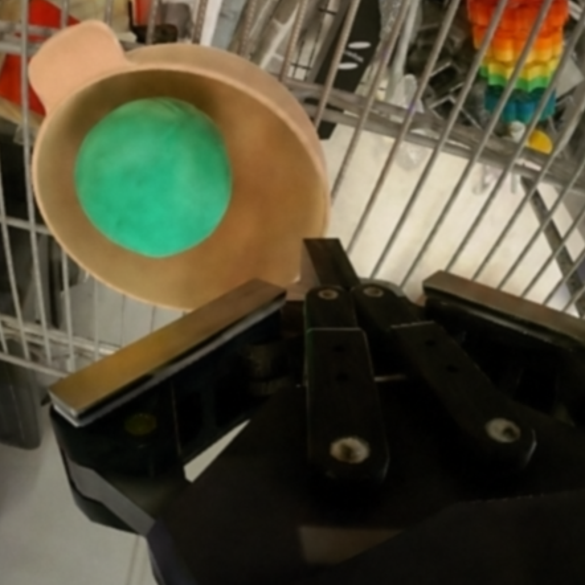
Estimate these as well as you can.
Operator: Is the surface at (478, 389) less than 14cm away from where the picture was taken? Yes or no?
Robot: Yes.
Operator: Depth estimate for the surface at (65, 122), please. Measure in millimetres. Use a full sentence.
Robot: In camera coordinates, the surface at (65, 122) has a depth of 190mm.
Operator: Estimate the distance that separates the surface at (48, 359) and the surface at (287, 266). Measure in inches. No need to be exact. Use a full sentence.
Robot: Measured in 3D, the distance from the surface at (48, 359) to the surface at (287, 266) is 10in.
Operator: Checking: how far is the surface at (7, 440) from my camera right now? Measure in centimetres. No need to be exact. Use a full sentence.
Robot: From the lens, the surface at (7, 440) is about 81cm away.
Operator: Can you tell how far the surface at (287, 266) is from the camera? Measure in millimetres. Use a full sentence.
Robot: The range from the camera to the surface at (287, 266) is 225mm.
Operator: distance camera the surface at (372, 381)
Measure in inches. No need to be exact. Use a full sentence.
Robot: The range from the camera to the surface at (372, 381) is 4in.
